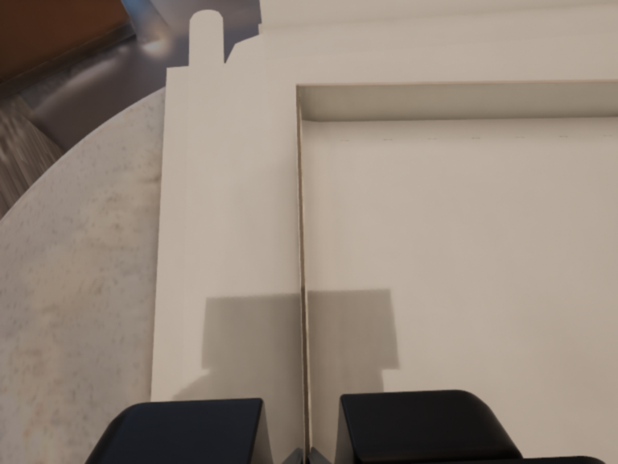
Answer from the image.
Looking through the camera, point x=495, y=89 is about 19.2 centimetres away.
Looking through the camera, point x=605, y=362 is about 16.5 centimetres away.
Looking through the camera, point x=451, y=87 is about 18.9 centimetres away.
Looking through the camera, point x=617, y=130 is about 21.3 centimetres away.
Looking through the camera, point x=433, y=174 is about 20.0 centimetres away.
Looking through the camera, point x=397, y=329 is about 16.9 centimetres away.
